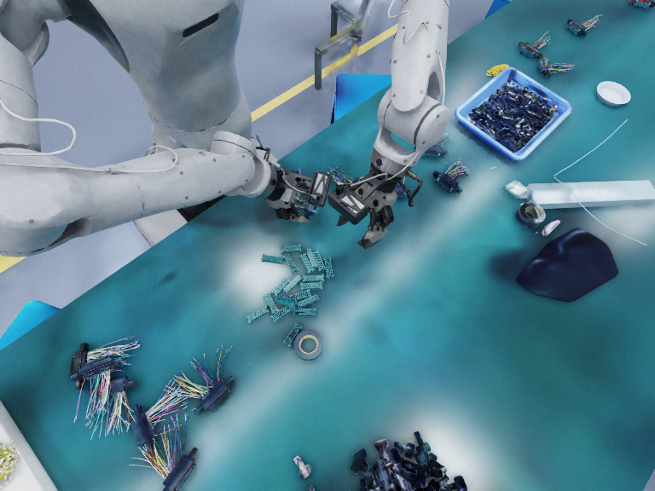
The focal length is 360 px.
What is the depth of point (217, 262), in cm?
87.7
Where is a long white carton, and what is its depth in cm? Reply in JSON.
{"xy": [599, 194], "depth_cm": 96.4}
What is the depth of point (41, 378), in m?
0.750
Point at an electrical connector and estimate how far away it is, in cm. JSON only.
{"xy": [223, 389], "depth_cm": 72.6}
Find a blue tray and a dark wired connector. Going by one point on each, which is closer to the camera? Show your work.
Blue tray: pixel (509, 72), depth ~ 117.4 cm
Dark wired connector: pixel (95, 372), depth ~ 71.8 cm
Compare the depths: 71.8 < 117.4
Closer: dark wired connector
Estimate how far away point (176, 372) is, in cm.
76.3
